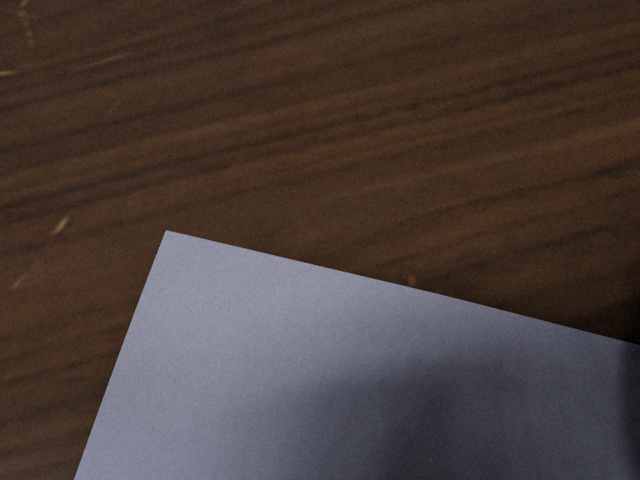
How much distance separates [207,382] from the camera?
17.5cm

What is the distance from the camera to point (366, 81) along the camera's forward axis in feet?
0.676

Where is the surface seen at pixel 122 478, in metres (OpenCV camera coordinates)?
(-0.046, 0.055, 0.168)

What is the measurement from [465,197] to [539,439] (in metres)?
0.064

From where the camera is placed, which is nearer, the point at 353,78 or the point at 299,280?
the point at 299,280

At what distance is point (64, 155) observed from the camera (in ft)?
0.659

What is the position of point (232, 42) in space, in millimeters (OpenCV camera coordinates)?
(-26, -58, 212)

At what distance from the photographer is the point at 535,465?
16.6cm

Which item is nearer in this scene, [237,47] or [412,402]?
[412,402]

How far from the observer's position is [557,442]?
0.167 metres

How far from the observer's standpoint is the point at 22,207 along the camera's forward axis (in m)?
0.195

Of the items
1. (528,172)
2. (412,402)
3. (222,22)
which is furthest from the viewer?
(222,22)

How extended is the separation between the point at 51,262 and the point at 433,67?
11.8 centimetres

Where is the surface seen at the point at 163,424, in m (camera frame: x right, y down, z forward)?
(-0.037, 0.044, 0.172)

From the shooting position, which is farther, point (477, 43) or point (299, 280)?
point (477, 43)

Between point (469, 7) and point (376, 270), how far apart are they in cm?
8.7

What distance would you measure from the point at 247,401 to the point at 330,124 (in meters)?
0.079

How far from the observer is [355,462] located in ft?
0.548

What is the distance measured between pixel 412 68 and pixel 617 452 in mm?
114

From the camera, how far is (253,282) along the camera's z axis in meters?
0.183

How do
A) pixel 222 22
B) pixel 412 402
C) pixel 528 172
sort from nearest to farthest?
1. pixel 412 402
2. pixel 528 172
3. pixel 222 22

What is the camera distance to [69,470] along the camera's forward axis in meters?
0.171

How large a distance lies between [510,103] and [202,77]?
0.288 feet
